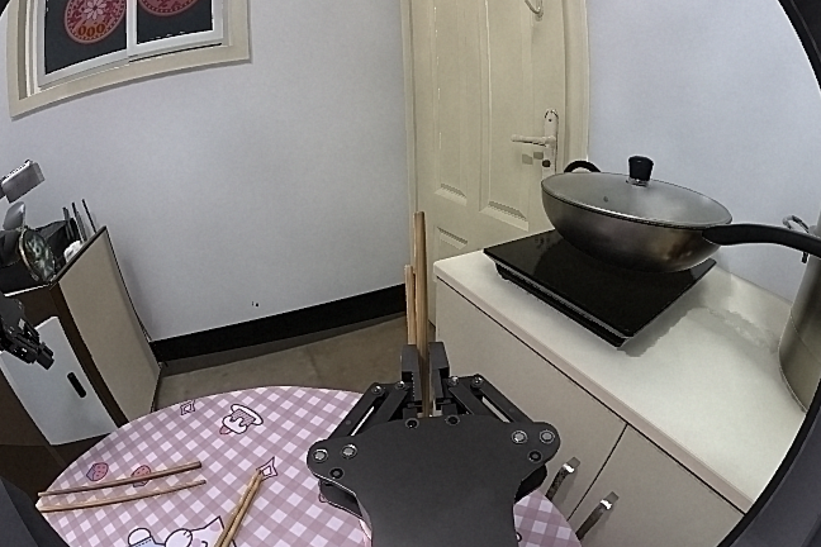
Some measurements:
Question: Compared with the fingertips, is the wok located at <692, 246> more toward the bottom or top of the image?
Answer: top

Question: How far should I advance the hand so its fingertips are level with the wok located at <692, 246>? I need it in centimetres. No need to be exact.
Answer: 18 cm

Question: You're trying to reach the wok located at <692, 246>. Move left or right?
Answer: right

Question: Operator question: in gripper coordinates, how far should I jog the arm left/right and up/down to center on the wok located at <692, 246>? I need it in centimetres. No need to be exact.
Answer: right: 37 cm, then down: 2 cm

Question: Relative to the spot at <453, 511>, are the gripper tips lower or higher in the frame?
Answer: higher

